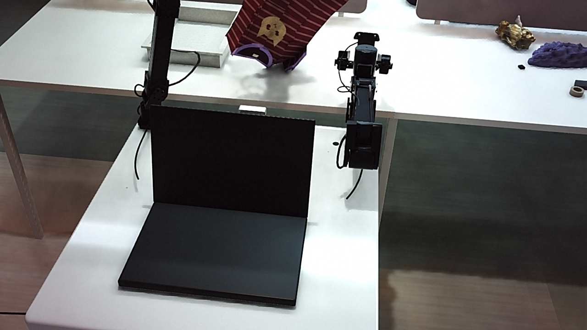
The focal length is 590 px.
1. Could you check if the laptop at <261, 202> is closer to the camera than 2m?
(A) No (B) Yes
(B)
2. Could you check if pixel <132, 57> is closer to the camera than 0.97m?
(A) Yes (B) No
(B)
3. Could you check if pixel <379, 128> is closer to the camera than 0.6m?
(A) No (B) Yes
(A)
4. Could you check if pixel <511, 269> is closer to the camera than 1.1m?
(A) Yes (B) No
(B)
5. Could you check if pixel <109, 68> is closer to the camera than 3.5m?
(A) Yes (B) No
(A)
